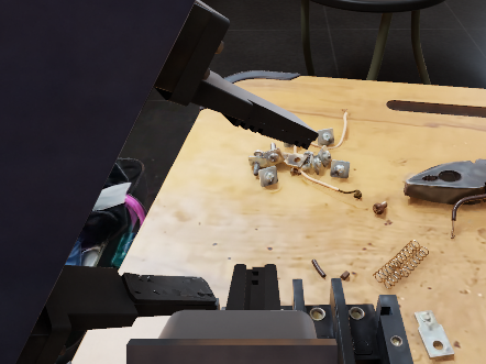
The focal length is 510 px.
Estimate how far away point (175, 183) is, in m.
0.364
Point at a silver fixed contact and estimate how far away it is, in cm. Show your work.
Pixel: (432, 331)
Edge pixels: (423, 311), (442, 358)
Span in the image = √((442 - 423)² + (358 - 311)²) = 51 px
Actual span ≈ 2.6 cm
Distance from the camera = focal length · actual span / span in the image = 510 · 2.6 / 51 = 26.0 cm
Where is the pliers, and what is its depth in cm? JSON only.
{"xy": [446, 183], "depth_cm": 33.7}
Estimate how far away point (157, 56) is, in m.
0.122
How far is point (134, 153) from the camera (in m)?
1.553
